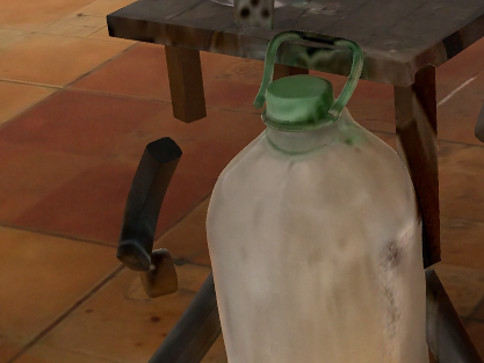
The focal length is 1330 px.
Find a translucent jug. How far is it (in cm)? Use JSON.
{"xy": [308, 348], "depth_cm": 104.2}
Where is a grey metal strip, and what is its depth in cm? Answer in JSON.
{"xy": [248, 6], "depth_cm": 104.1}
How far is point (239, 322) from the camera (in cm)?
106.5
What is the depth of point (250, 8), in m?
1.04
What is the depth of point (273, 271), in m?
1.02
